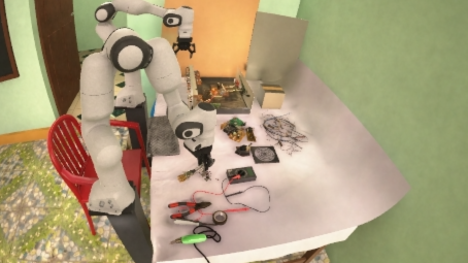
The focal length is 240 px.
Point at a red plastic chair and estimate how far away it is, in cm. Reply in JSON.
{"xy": [81, 183], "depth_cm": 99.5}
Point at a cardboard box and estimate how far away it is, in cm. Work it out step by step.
Position in the image: (270, 97)
Endpoints: (257, 95), (283, 98)
Span in the image = √((283 - 257)² + (98 - 95)²) = 26 px
Physical span ≈ 18.2 cm
Distance = focal length × physical span / span in the image = 240 × 18.2 / 26 = 168.0 cm
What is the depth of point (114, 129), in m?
2.080
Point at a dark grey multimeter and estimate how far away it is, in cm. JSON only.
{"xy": [237, 174], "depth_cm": 113.3}
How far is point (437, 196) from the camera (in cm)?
81.8
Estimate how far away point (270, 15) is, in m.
1.550
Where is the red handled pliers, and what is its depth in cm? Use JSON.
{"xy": [202, 204], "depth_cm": 100.3}
